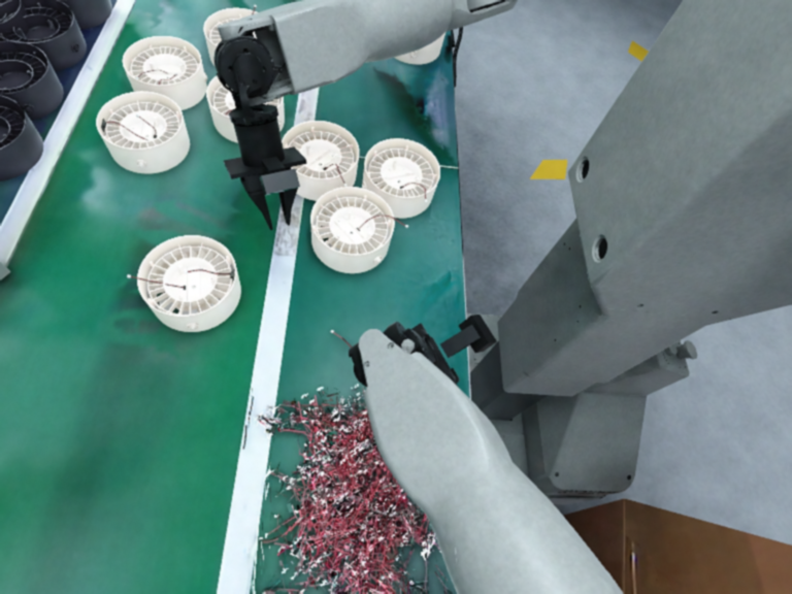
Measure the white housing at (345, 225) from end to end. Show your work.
Actual span ~ 15.1 cm
Edge pixels: (315, 202), (385, 256)
Apparent span = sqrt((385 - 315)**2 + (256 - 202)**2) = 88 px
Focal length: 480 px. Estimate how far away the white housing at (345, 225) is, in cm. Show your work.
Distance = focal length * actual span / apparent span = 480 * 15.1 / 88 = 82.4 cm
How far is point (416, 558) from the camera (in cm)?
64.7
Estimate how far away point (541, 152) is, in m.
2.125
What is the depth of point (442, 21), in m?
0.696
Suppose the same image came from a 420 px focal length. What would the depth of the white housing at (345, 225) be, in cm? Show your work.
Distance = focal length * actual span / apparent span = 420 * 15.1 / 88 = 72.1 cm
